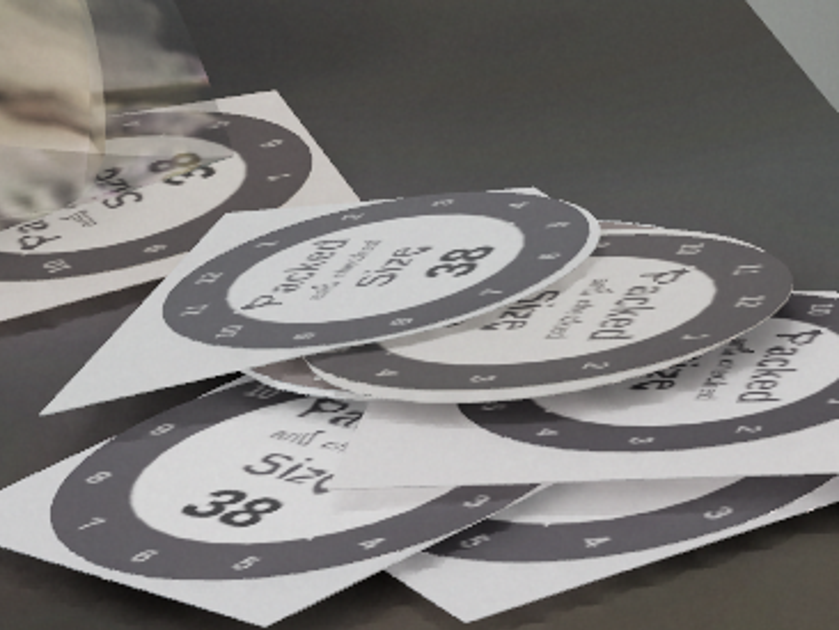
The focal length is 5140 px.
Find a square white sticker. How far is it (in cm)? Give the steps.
Location: (251, 294)
Opposite edges: (130, 315), (591, 215)
Apparent span = sqrt((591 - 130)**2 + (315 - 215)**2) = 472 px
Actual span ~ 5.2 cm
Distance = focal length * actual span / apparent span = 5140 * 5.2 / 472 = 56.6 cm
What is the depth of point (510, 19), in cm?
64.7
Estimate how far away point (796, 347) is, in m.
0.529
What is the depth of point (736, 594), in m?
0.489
